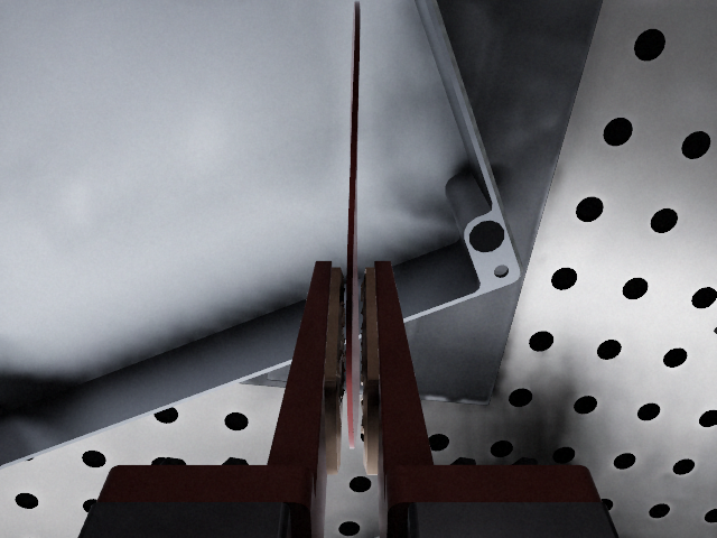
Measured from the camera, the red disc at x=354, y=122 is 13.7 cm away.
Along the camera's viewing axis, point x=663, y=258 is 31.2 cm out.
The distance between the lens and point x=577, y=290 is 31.8 cm.
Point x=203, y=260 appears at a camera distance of 28.0 cm.
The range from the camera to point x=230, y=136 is 25.5 cm.
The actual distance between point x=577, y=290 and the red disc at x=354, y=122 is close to 21.2 cm.
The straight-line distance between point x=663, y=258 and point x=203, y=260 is 20.5 cm.
